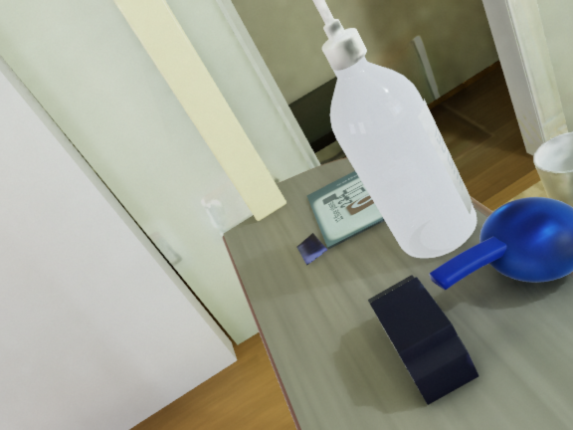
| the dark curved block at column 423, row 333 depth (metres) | 0.408 |
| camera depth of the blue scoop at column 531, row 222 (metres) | 0.436 |
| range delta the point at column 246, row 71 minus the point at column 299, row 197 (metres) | 1.044 |
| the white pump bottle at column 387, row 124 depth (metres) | 0.453 |
